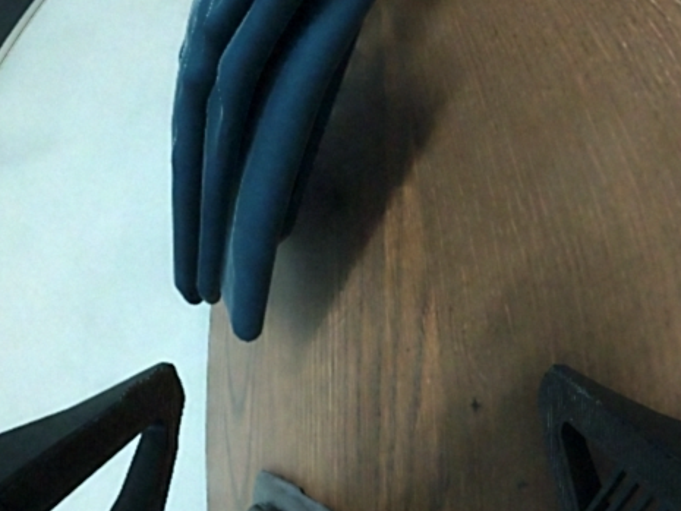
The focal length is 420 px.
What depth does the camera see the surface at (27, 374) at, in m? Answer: Somewhere near 0.341m.
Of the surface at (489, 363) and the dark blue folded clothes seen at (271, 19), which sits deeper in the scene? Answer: the surface at (489, 363)
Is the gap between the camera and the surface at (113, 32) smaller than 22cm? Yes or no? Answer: no
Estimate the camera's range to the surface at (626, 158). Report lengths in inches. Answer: 4.7in from the camera.
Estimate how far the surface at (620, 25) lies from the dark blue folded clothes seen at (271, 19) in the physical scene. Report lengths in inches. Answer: approx 5.3in
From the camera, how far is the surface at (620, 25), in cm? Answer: Approximately 12.3cm.
